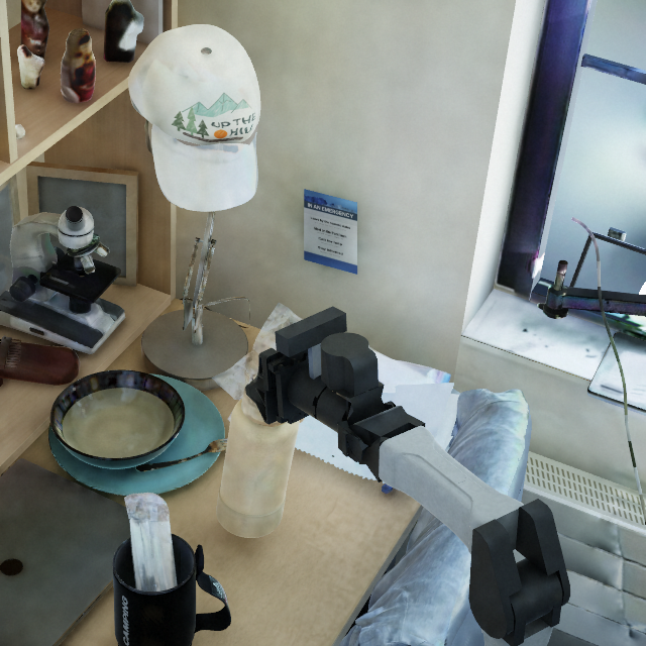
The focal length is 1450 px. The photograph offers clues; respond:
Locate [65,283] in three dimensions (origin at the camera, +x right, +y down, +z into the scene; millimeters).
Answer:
(-407, -63, 2284)

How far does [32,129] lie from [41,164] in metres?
0.392

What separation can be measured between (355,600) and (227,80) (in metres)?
0.727

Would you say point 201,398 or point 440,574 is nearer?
point 440,574

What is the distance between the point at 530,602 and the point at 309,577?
559 mm

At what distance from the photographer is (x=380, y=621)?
179.8 centimetres

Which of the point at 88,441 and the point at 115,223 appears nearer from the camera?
the point at 88,441

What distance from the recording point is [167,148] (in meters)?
1.973

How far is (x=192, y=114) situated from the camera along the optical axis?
192.5 centimetres

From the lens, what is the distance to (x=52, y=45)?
2156mm

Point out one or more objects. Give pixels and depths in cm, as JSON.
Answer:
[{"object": "white cap", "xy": [208, 85], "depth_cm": 190.7}, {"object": "white packet", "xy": [157, 573], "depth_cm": 181.6}, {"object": "cream water bottle", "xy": [263, 451], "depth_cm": 189.8}, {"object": "bowl", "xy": [126, 432], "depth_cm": 219.8}, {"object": "nesting doll", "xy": [85, 78], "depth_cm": 200.3}]

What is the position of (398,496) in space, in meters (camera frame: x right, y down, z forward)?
(0.112, 0.258, 2.154)

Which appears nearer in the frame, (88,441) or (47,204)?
(88,441)

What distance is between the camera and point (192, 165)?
6.449 ft

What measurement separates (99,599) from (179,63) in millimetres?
725

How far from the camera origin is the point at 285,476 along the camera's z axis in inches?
77.09

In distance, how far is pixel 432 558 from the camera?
6.073 ft

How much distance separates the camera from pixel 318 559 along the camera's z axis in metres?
2.043
